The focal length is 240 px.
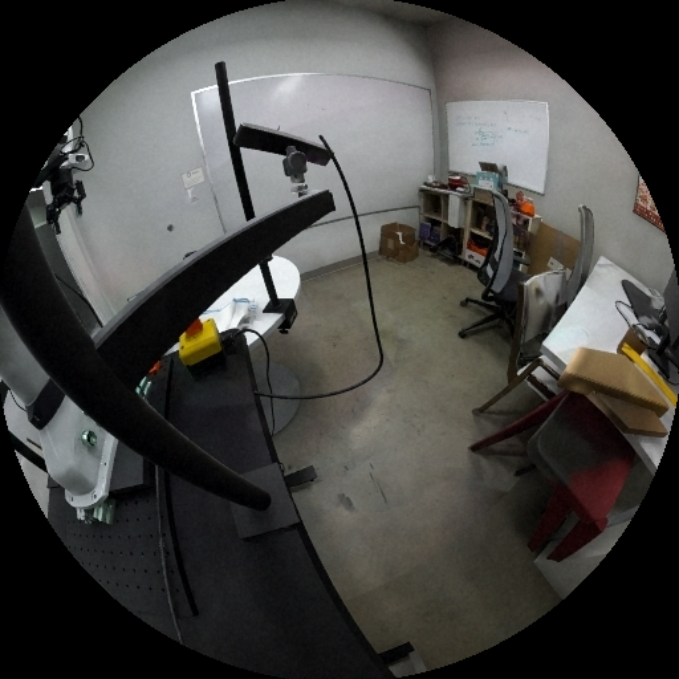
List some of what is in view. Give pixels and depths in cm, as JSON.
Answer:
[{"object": "yellow emergency stop box", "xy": [192, 348], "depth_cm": 34.3}, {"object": "desk chair", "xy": [504, 276], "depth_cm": 110.3}, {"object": "black pole stand", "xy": [224, 104], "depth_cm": 31.0}]

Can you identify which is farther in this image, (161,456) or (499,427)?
(499,427)

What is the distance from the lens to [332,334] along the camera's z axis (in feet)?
5.532

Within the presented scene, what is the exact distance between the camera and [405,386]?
1.290 meters

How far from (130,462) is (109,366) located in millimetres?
282

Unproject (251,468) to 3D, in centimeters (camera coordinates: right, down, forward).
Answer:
(-11.1, 16.3, 25.4)

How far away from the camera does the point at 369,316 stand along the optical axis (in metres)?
1.796

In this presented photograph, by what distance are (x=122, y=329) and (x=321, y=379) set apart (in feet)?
4.417

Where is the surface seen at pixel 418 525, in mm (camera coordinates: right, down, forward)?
(331, 782, 739)

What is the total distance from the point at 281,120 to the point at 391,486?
8.354 feet

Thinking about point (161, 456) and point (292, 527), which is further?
point (292, 527)

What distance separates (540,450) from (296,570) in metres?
0.594

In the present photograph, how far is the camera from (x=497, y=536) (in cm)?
60.2

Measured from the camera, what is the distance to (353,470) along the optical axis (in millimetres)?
978

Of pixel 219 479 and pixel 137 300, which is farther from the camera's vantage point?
pixel 219 479

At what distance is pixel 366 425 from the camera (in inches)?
45.15

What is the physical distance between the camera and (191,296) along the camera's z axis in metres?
0.111

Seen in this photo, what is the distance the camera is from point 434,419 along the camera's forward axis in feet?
3.642
